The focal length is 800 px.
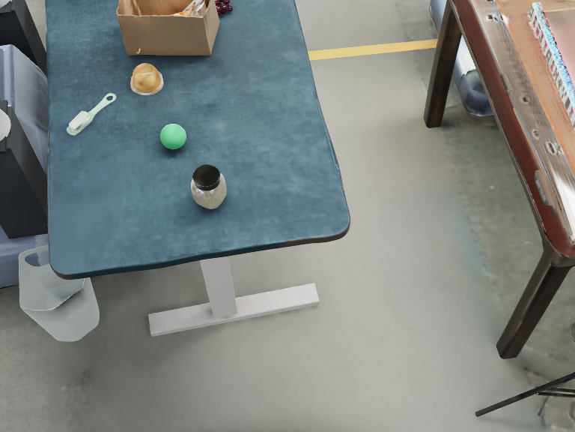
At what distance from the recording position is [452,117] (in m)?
3.020

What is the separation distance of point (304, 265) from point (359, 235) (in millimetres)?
226

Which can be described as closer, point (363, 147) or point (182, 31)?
point (182, 31)

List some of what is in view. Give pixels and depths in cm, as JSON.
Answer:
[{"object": "light green brush", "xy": [81, 119], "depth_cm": 208.6}, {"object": "green ball", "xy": [171, 136], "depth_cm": 200.0}, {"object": "orange jelly cup", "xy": [143, 85], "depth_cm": 212.6}, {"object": "beige jar", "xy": [199, 196], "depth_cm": 190.7}]

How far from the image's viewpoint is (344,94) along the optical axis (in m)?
3.090

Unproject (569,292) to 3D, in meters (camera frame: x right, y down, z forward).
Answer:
(0.929, 0.253, 2.635)

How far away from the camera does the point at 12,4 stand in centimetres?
233.5

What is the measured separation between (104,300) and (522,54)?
4.985ft

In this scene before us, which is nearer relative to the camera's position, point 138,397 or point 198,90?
point 198,90

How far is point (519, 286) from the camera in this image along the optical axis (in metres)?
2.651

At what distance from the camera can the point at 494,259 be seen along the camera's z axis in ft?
8.871

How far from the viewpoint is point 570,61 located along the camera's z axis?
2.180 meters

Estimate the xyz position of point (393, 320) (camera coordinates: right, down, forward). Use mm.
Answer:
(344, 339, 2597)

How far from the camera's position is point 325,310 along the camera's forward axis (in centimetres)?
262.0

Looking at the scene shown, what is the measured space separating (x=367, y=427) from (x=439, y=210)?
0.817 meters

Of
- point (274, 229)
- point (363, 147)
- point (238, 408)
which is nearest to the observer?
point (274, 229)

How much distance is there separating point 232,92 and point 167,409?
1003mm

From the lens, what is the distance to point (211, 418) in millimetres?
2443
